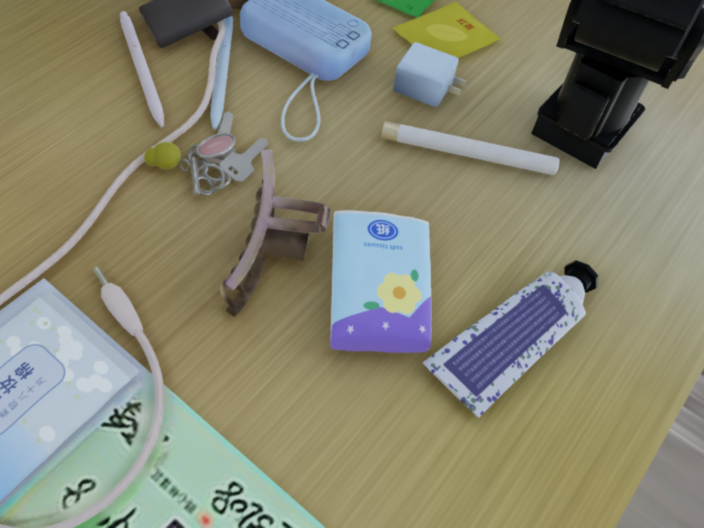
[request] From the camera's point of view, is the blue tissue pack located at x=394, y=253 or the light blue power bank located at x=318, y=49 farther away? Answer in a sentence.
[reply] Given the light blue power bank located at x=318, y=49 and the blue tissue pack located at x=394, y=253, the farther one from the lens is the light blue power bank.
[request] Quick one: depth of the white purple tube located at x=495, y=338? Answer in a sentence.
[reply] Measured from the camera, the white purple tube located at x=495, y=338 is 474 millimetres away.
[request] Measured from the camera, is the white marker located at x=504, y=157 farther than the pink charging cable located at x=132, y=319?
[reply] Yes.
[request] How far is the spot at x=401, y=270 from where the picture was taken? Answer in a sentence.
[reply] Relative to the camera, the spot at x=401, y=270 sits at a depth of 475 millimetres.
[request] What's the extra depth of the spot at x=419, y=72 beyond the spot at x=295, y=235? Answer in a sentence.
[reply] The spot at x=419, y=72 sits deeper in the scene than the spot at x=295, y=235, by 103 millimetres.
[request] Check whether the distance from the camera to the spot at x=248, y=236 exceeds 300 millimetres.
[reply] Yes.
